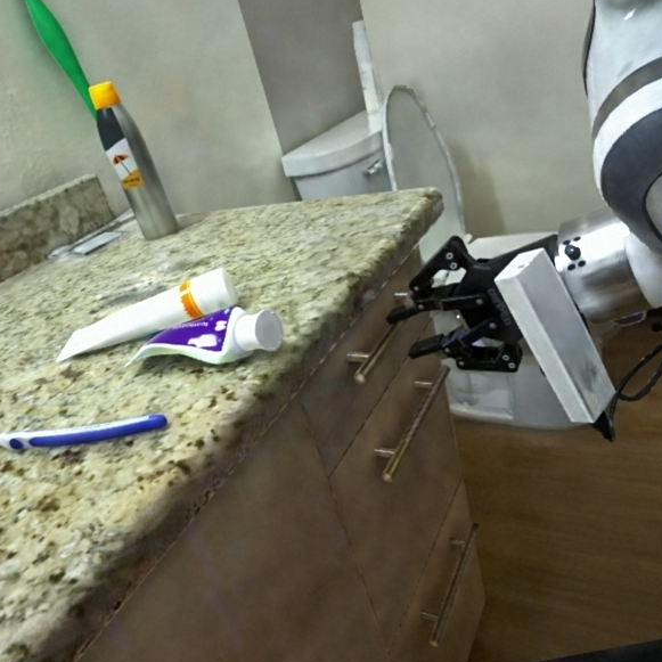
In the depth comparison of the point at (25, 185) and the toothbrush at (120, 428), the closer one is the toothbrush at (120, 428).
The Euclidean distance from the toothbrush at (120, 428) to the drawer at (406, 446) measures 12.7 inches.
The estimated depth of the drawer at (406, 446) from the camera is 23.9 inches.
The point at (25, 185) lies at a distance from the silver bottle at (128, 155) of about 8.3 inches.
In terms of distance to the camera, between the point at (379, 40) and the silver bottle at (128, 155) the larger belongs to the point at (379, 40).
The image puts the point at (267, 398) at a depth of 15.6 inches.
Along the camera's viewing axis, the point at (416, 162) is 55.7 inches out.
